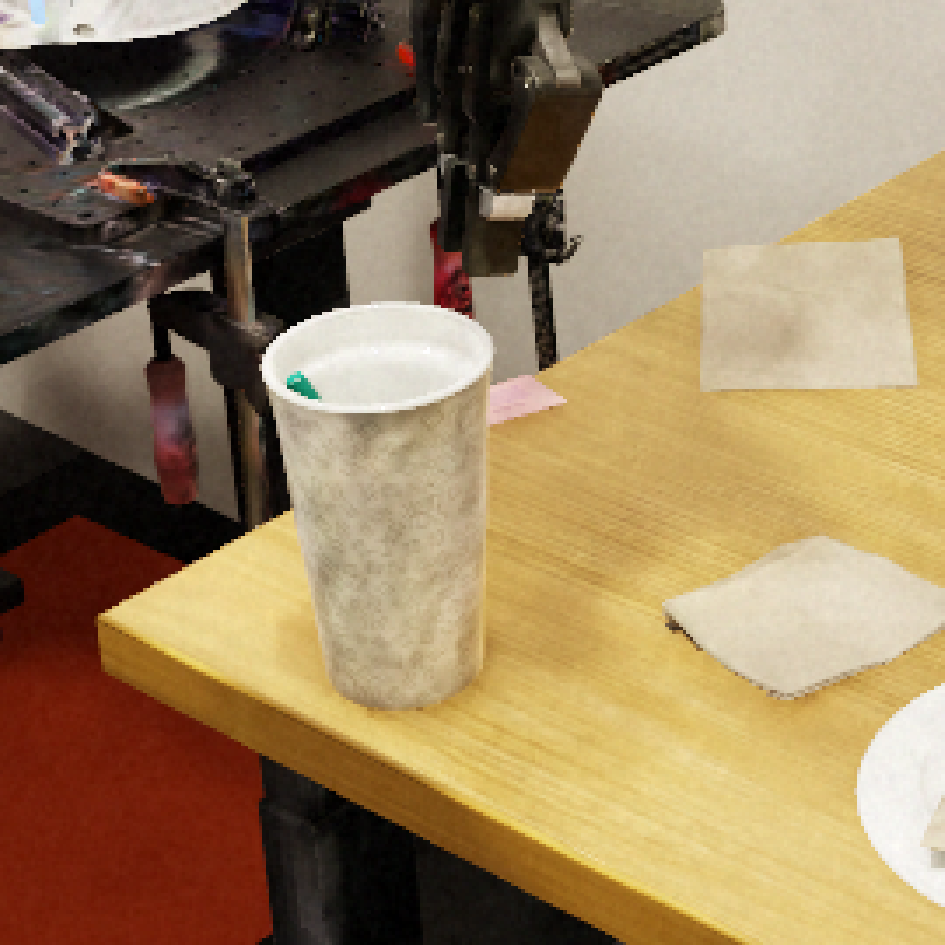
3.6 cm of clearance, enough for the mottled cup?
no

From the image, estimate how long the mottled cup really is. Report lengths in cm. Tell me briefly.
16.2 cm, roughly.

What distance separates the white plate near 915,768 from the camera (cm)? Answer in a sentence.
It's 117.3 cm away.

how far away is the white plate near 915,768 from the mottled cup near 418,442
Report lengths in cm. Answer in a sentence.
It's about 22.8 cm.

